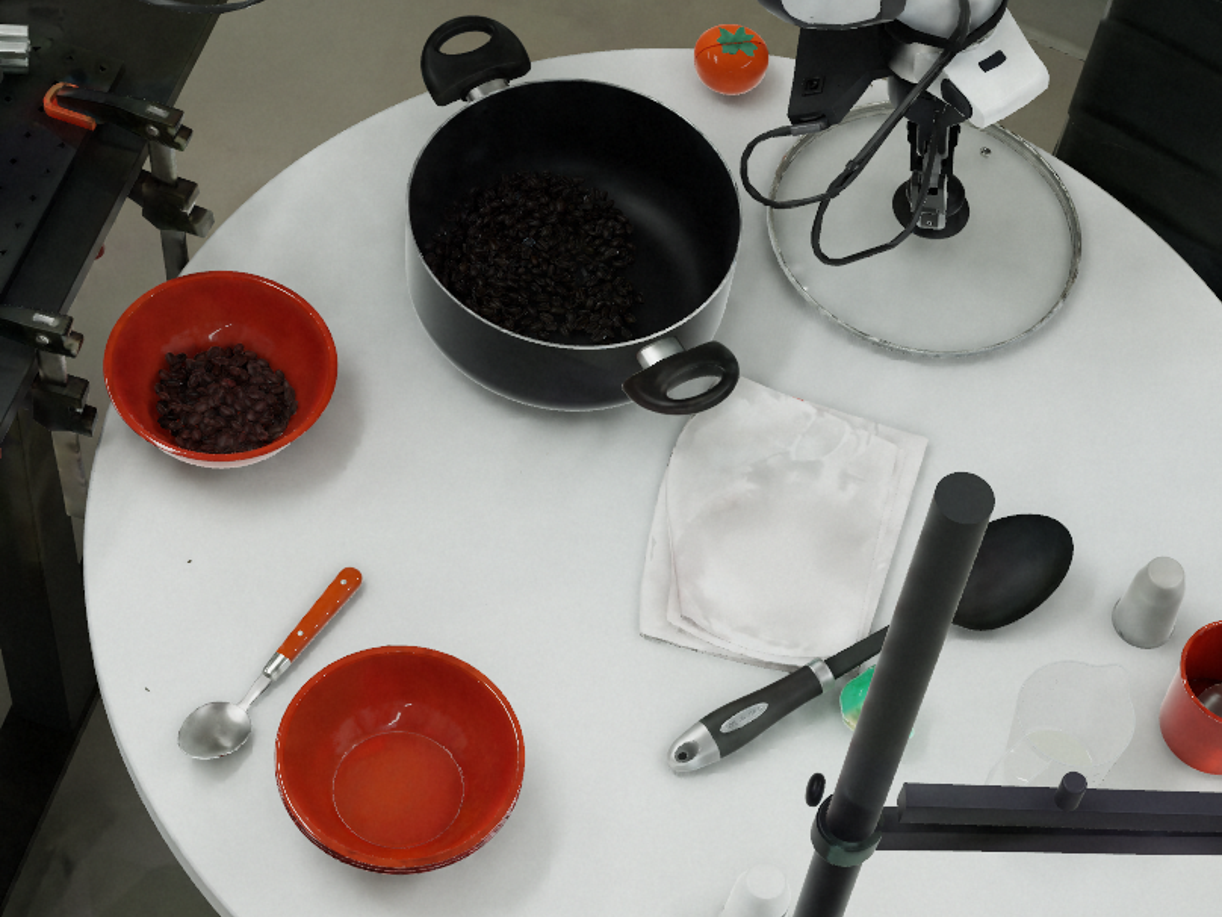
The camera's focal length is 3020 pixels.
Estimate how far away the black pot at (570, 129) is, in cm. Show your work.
Real span ≈ 24.9 cm
Edges: (405, 208), (743, 222)
Span in the image = sqrt((743 - 405)^2 + (222 - 208)^2) = 338 px
Distance from the camera = focal length * real span / span in the image = 3020 * 24.9 / 338 = 222.5 cm
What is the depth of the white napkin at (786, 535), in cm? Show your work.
Real span ≈ 17.5 cm
Edges: (657, 496), (888, 566)
Span in the image = sqrt((888 - 657)^2 + (566 - 496)^2) = 241 px
Distance from the camera = focal length * real span / span in the image = 3020 * 17.5 / 241 = 219.3 cm
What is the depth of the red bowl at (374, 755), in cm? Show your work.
Real span ≈ 16.3 cm
Edges: (274, 756), (524, 756)
Span in the image = 524 - 274 = 250 px
Distance from the camera = focal length * real span / span in the image = 3020 * 16.3 / 250 = 196.9 cm
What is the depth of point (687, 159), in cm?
226.7
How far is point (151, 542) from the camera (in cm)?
211.5
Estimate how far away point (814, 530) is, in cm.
218.5
